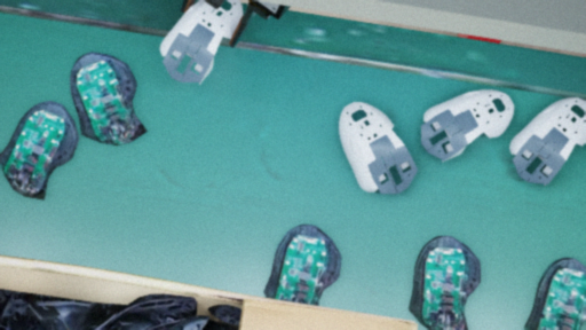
Operator: Tell me the distance from the viewpoint to the spot at (x=62, y=236). Report lengths in metres. Roughly is fine. Reply in plain English.
Robot: Its depth is about 2.2 m.
Operator: What's the as-the-crow-flies distance from the spot at (x=298, y=322) to the white mouse shell at (x=211, y=38), in metres? Roughly is fine. Reply in plain English.
Robot: Close to 0.3 m.
Operator: The spot at (x=354, y=38) to the spot at (x=278, y=266), how far, in metres? Roughly is fine. Reply in plain English.
Robot: They're about 0.3 m apart.
